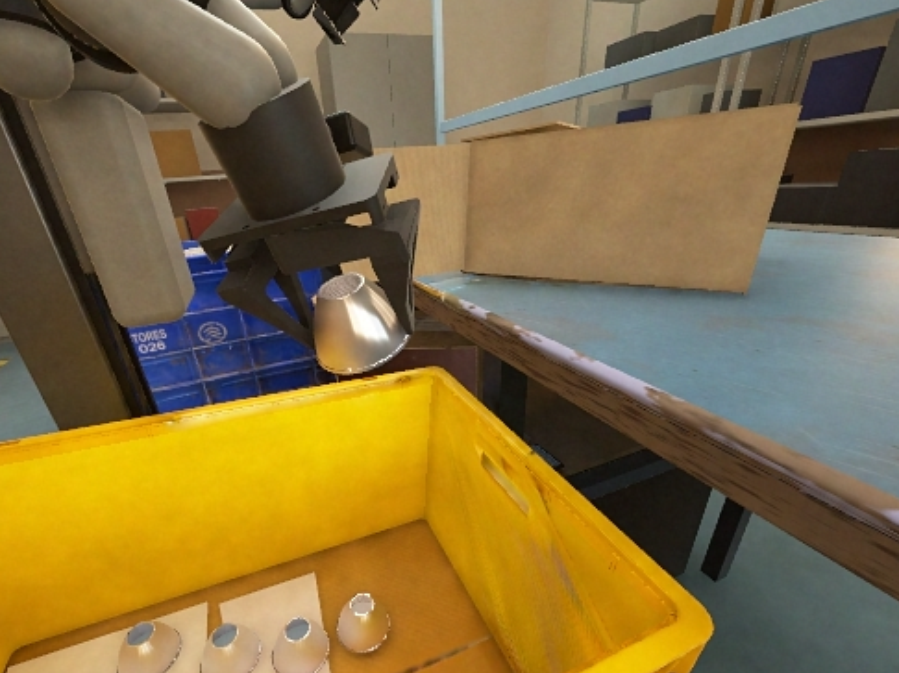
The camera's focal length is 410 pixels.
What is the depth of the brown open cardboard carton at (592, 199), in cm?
45.2
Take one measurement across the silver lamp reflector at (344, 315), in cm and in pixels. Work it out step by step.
Physical span ≈ 6.9 cm
Edge pixels: (325, 282), (375, 367)
Span in pixels = √((375 - 325)² + (367 - 282)²) = 99 px
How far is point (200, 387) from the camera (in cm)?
122.3
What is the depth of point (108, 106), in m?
0.483
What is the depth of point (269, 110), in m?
0.176
